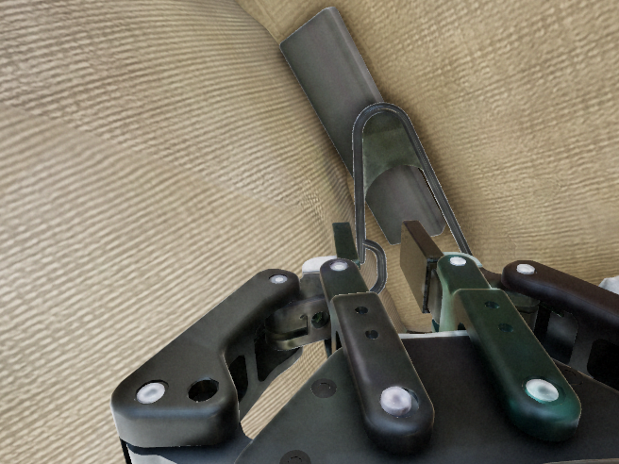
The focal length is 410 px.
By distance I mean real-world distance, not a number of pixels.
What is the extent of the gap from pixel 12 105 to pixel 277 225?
0.474 feet

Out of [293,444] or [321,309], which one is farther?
[321,309]

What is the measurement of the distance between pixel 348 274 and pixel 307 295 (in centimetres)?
1.4

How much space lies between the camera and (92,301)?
0.20 meters

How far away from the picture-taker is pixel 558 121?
0.748ft

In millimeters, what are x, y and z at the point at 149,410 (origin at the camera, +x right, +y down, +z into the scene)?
(-29, 32, 76)

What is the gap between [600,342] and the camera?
105mm

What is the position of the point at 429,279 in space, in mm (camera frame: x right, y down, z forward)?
(40, 16, 135)

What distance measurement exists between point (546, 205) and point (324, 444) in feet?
0.81

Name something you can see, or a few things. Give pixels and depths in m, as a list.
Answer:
- dark grey block (319, 69): 0.292 m

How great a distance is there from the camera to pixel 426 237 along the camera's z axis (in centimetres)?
14.8

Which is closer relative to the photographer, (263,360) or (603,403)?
(603,403)

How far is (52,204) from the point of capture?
195 mm

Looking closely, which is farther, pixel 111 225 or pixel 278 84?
pixel 278 84

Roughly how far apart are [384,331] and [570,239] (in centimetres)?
23.1

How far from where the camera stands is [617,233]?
0.790ft

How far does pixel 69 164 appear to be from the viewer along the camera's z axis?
0.652 ft

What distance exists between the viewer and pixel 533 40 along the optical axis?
0.21m
